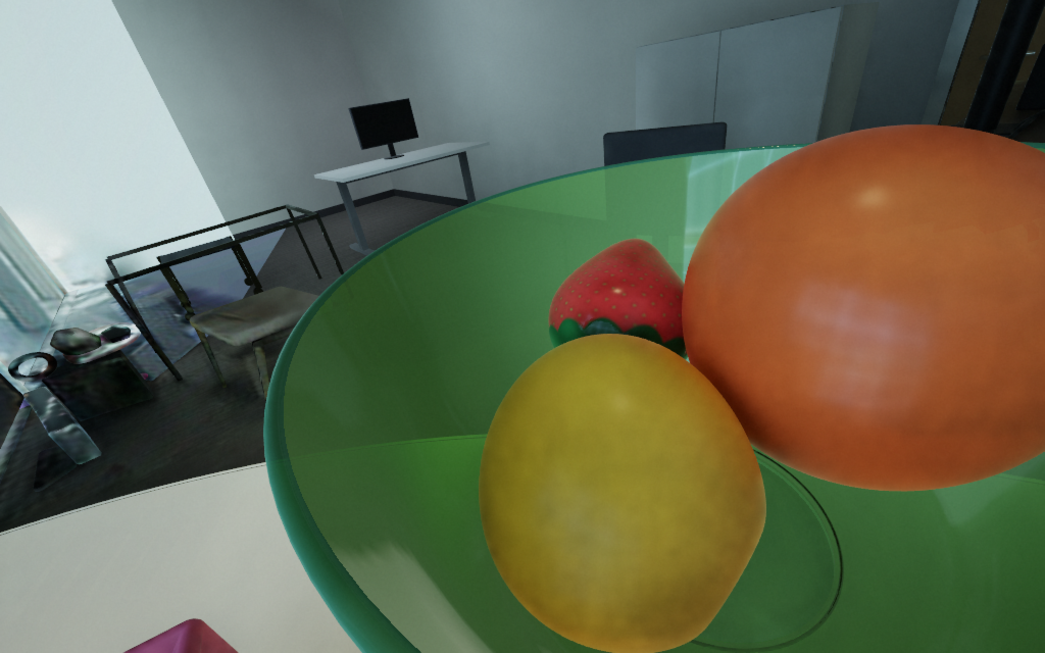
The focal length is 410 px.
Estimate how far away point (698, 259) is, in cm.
9.1
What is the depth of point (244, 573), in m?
0.123
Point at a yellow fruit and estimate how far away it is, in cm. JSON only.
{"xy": [642, 483], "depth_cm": 6.4}
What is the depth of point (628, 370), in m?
0.075
